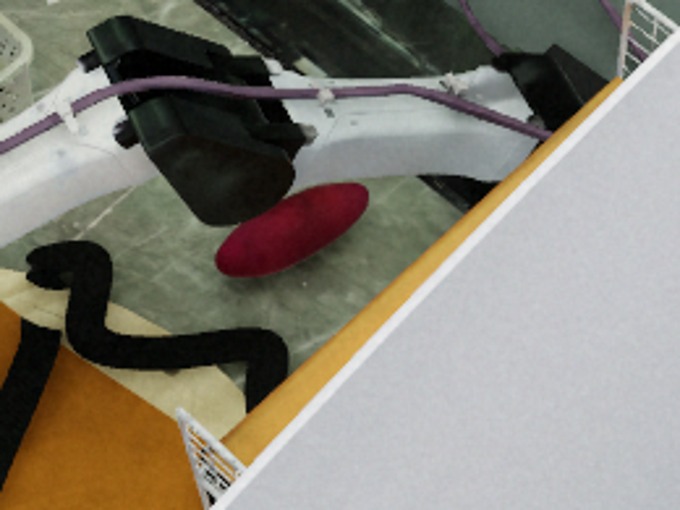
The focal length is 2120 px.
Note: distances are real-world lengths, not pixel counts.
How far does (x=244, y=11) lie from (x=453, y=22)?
161 mm

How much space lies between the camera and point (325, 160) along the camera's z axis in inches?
50.17

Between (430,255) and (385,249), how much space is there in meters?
0.479

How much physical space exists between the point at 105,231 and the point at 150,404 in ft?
0.476

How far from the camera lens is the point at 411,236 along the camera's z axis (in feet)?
4.991

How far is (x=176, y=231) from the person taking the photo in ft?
5.047

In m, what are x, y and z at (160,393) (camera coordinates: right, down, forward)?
(-0.123, 0.095, 1.474)

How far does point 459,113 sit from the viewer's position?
4.367 feet

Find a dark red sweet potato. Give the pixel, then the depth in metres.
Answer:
[270,244], 1.480 metres

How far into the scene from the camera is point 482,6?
1.611 metres

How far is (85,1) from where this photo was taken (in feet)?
5.390

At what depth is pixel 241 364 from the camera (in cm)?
148.3

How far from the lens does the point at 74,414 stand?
4.821ft

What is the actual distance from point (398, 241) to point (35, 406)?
0.279 meters

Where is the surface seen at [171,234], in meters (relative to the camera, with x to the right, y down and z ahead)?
(-0.121, -0.015, 1.538)
